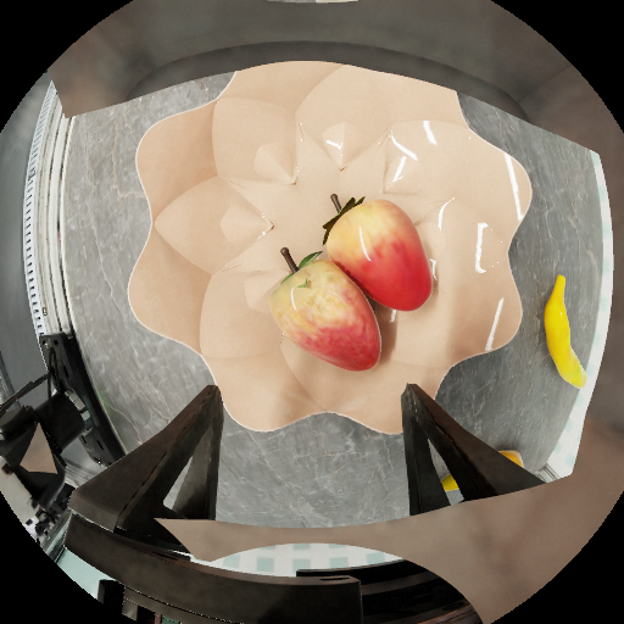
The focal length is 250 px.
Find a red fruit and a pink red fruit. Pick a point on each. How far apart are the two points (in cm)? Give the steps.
Red fruit: at (372, 256), depth ≈ 12.2 cm
Pink red fruit: at (305, 299), depth ≈ 12.0 cm
Gap in the image plane ≈ 4.1 cm
Depth gap = 12.2 − 12.0 = 0.2 cm
Distance = √(gap in the image plane² + depth gap²) = √(4.1² + 0.2²) = 4.1 cm
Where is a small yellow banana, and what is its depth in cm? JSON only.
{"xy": [560, 352], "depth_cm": 17.3}
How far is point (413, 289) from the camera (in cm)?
12.6
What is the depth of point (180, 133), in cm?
10.5
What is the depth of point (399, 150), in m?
0.14
